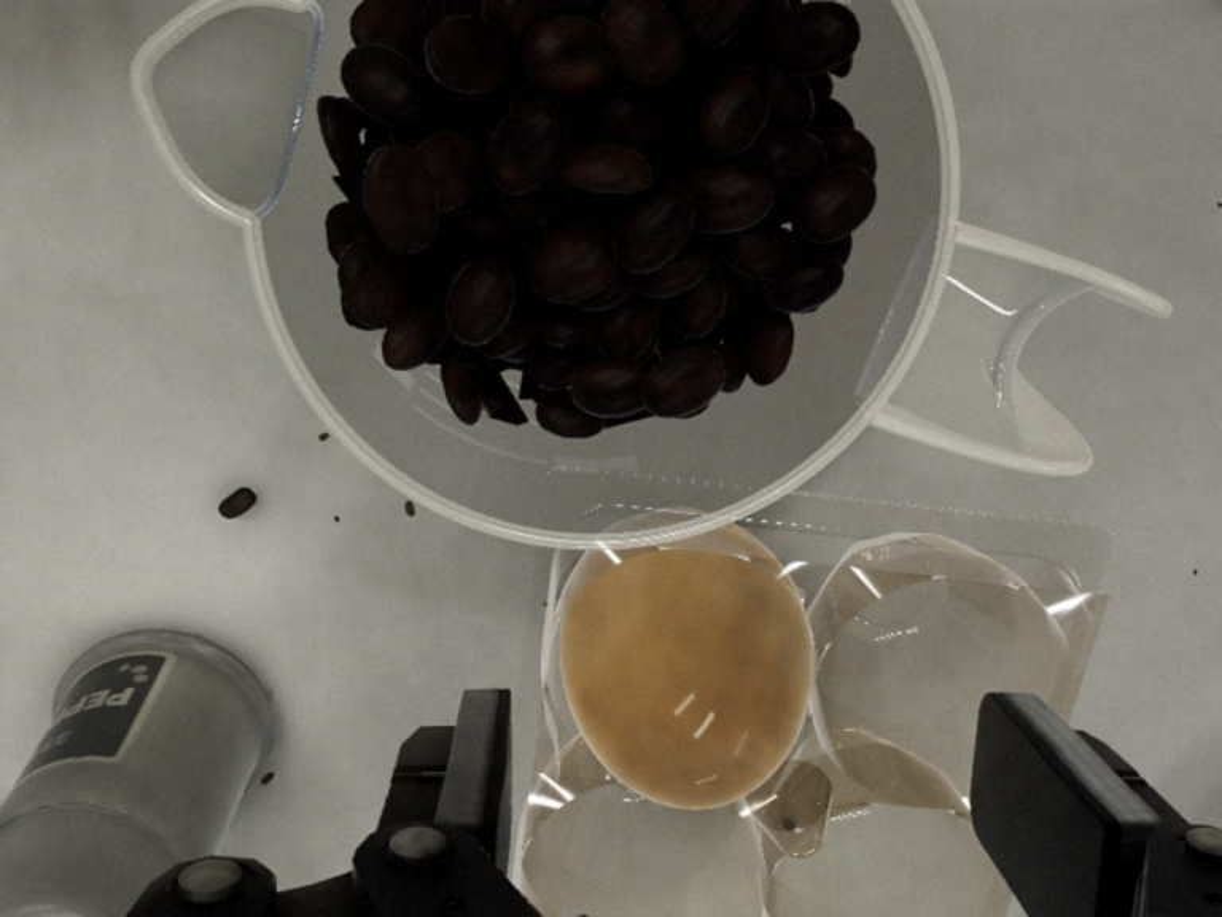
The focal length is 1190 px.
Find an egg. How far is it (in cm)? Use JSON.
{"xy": [692, 664], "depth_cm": 18.7}
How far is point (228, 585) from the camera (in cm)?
24.6
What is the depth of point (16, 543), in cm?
24.0
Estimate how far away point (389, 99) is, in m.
0.146
